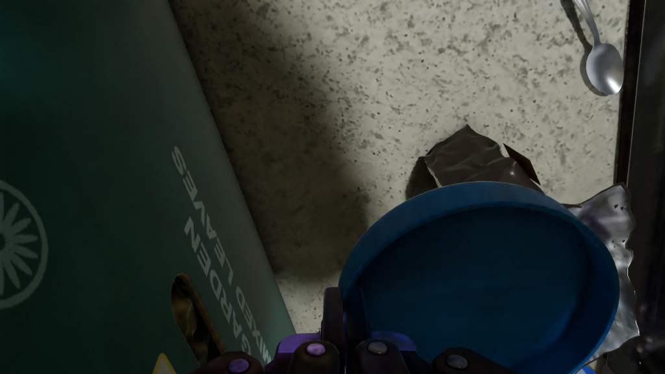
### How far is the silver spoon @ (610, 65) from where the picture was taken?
363 millimeters

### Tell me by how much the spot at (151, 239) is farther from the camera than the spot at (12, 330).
85 millimeters

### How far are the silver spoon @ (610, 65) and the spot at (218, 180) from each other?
368 millimeters

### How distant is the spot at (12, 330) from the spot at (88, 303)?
31 millimeters

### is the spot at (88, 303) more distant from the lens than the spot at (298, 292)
No

